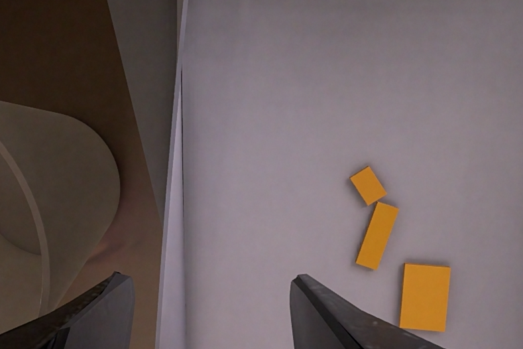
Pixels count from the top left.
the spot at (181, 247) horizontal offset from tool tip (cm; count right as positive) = -1.5
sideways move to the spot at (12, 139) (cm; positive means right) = -18.1
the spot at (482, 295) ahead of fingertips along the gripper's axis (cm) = 5.2
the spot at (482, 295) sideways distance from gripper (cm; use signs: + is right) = 12.8
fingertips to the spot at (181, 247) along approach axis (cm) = 6.7
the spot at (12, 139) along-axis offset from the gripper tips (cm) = 25.4
